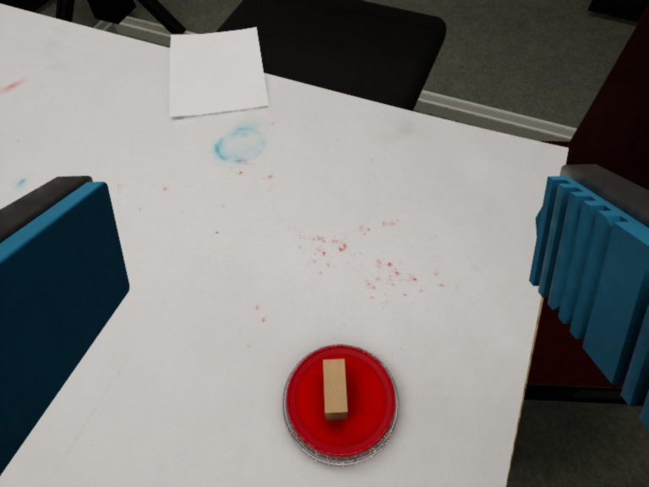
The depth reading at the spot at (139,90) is 0.528 m.
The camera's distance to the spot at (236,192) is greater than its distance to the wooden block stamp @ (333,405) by 0.142 m.
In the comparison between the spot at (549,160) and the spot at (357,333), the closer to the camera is the spot at (357,333).
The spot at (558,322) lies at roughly 0.796 m from the camera.
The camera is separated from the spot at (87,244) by 0.075 m.
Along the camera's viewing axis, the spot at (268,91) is 0.523 m out.
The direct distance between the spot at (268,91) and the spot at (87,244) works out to 0.479 m.
